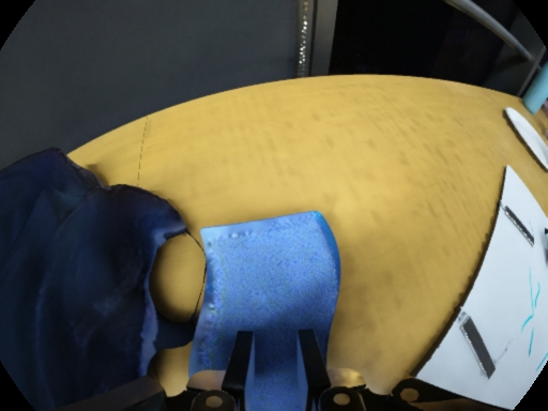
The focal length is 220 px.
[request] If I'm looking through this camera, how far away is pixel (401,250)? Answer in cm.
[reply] It's roughly 12.0 cm from the lens.
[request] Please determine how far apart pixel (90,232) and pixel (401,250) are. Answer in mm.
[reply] 176 mm
